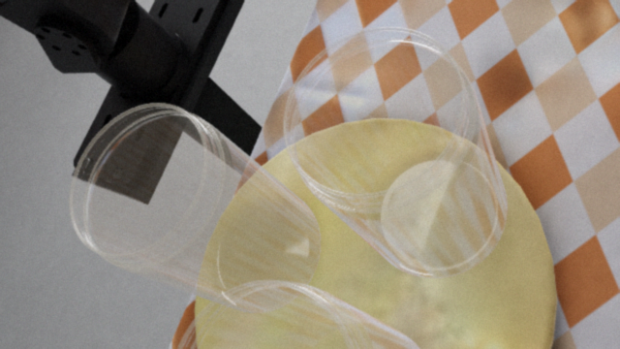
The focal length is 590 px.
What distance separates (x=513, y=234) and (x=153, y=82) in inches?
11.50

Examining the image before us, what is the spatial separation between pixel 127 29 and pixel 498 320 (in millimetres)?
318

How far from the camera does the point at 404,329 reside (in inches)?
12.94

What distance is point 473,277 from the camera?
1.064ft

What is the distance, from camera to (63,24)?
371 millimetres

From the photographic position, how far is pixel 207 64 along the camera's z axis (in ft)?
1.614

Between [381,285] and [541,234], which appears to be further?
[381,285]

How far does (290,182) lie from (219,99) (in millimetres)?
184

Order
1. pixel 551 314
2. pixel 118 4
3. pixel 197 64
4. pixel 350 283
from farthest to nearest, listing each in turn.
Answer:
pixel 197 64, pixel 118 4, pixel 350 283, pixel 551 314

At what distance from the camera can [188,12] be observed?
0.503 m

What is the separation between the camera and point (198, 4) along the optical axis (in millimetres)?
501

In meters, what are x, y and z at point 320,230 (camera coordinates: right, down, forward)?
(0.006, 0.035, 0.371)

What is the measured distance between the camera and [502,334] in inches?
12.13

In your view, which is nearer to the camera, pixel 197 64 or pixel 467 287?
pixel 467 287

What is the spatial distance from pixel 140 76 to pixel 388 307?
0.258m

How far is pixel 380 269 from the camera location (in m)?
0.346

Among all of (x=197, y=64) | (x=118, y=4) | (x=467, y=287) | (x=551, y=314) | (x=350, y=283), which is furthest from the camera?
(x=197, y=64)

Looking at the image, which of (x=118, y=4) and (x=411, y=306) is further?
(x=118, y=4)

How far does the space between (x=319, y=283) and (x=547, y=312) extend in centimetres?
12.8

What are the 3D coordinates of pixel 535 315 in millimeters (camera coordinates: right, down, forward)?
(116, 73, 305)

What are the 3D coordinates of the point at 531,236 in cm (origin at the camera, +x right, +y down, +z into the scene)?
(11.9, 3.3, 32.0)

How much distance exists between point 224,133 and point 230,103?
0.029m

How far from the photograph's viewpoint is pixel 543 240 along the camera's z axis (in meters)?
0.318
